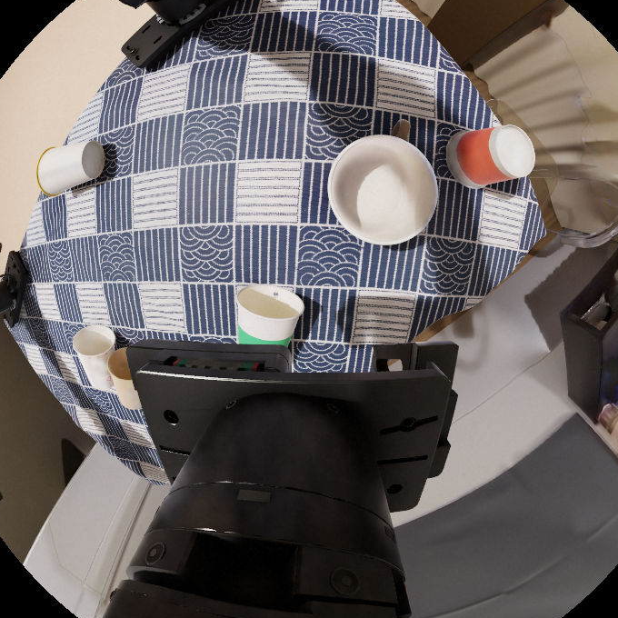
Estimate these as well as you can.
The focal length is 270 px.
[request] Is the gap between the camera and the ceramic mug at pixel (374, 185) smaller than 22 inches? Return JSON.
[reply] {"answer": true}
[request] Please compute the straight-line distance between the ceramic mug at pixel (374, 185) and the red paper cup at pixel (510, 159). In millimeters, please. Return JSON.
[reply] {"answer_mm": 153}
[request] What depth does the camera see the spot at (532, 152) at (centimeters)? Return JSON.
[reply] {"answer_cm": 17.3}
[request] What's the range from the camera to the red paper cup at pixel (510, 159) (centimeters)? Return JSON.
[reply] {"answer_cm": 18.1}
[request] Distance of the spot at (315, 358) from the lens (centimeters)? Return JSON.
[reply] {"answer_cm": 36.5}
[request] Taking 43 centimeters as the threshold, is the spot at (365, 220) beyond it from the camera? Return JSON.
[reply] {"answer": false}
